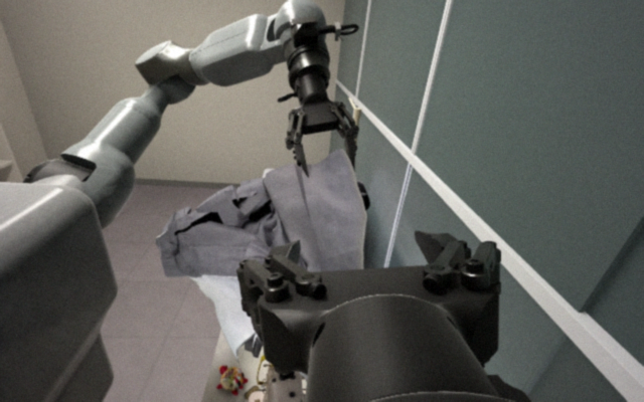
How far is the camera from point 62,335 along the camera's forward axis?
0.38 m

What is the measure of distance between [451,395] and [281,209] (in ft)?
1.30

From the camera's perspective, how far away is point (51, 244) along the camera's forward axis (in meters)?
0.35

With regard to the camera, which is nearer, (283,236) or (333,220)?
(333,220)

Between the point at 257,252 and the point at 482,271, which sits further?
the point at 257,252

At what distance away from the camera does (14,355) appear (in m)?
0.31

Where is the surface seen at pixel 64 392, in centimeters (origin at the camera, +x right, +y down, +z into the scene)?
(-35.0, 26.1, 41.2)

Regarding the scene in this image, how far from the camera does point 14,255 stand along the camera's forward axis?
1.018 ft

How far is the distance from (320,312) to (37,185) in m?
0.48

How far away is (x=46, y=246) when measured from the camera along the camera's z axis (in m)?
0.34

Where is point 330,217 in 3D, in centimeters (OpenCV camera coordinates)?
(1.2, 2.3, 41.1)

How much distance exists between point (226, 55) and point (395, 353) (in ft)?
2.03

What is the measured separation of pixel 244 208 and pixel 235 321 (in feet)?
0.62

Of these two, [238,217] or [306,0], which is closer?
[238,217]

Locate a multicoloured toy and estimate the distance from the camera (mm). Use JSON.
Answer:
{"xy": [230, 376], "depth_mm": 794}

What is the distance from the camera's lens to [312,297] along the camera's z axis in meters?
0.12

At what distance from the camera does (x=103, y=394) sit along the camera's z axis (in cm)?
50.1

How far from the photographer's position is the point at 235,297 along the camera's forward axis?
1.679 feet
